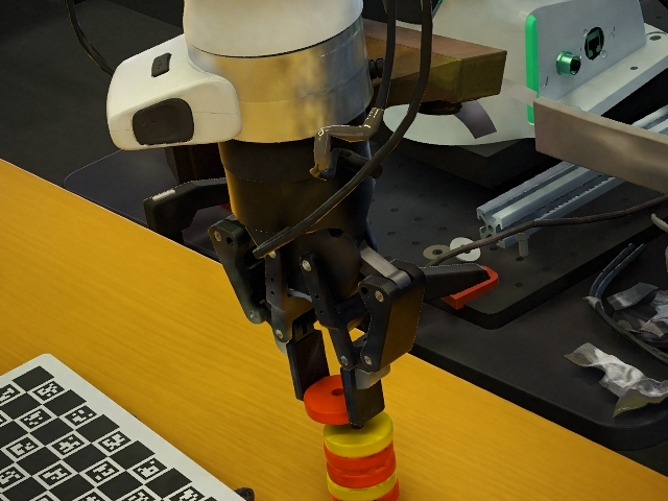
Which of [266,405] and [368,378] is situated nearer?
[368,378]

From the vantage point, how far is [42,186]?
1.64m

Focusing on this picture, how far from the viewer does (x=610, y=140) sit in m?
1.37

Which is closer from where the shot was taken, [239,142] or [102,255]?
[239,142]

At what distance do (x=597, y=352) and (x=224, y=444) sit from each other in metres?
0.24

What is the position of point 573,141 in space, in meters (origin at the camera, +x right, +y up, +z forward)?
(0.150, 0.068, 1.390)

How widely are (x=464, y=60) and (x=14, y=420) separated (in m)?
0.38

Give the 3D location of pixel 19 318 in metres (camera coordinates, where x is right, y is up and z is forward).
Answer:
(-0.207, -0.045, 1.460)

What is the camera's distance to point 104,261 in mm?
1515

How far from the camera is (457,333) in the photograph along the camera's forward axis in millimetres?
1423

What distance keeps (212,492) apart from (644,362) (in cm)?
30.2

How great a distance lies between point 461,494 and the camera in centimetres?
121.5

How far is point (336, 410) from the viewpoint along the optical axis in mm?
1182

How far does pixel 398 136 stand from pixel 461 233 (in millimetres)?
467

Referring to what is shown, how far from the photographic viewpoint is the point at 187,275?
1.48 meters

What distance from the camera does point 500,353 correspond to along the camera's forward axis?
4.572 feet

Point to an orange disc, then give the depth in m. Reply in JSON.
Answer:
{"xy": [327, 391], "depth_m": 1.199}
